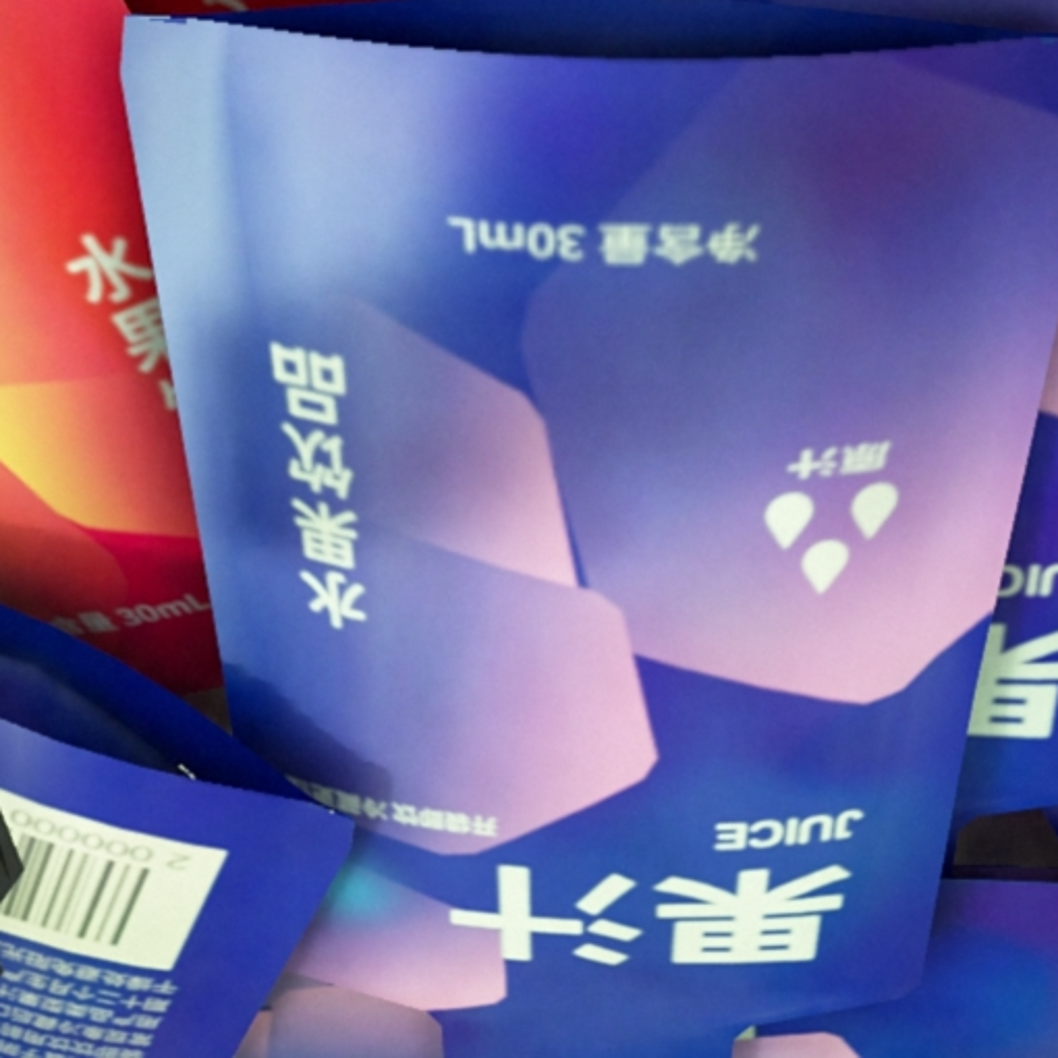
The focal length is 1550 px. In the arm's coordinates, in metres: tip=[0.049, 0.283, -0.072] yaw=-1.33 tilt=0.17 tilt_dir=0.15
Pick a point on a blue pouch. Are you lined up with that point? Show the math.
Blue pouch: pixel (494, 544)
Spot straight below the gripper: (601, 625)
Error right in the picture ≈ -0.008 m
Error up in the picture ≈ 0.008 m
Picture right, in the arm's axes = (cos(yaw), sin(yaw)) = (cos(-1.33), sin(-1.33)) = (0.238, -0.971)
Picture up, in the arm's axes = (-sin(yaw), cos(yaw)) = (0.971, 0.238)
Move = error right × picture right + error up × picture up = -0.008 × (0.238, -0.971) + 0.008 × (0.971, 0.238) = (0.006, 0.010) m
New position = tip + move = (0.049, 0.283) + (0.006, 0.010) = (0.055, 0.293) m
Distance to move = √(0.006² + 0.010²) = 0.012 m
Lined up (within 0.02 m)? 0.012 < 0.02, so yes
